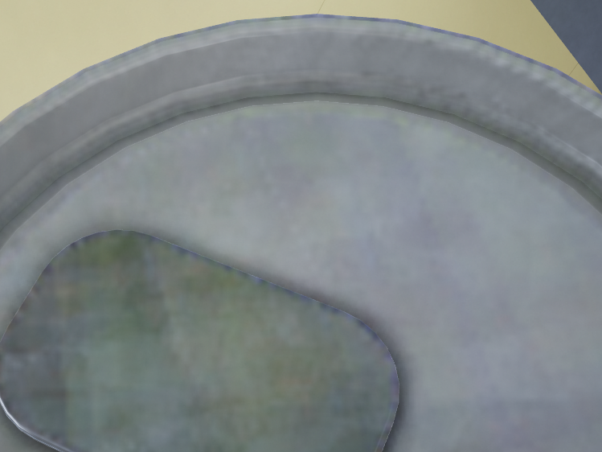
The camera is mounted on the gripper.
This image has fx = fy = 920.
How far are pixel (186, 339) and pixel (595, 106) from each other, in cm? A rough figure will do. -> 3 cm
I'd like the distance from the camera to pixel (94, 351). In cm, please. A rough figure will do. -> 5 cm
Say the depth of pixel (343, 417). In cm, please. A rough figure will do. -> 5 cm
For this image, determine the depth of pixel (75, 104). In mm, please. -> 61 mm
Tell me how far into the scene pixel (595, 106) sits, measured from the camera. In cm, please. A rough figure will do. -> 6 cm
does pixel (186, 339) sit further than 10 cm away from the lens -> no
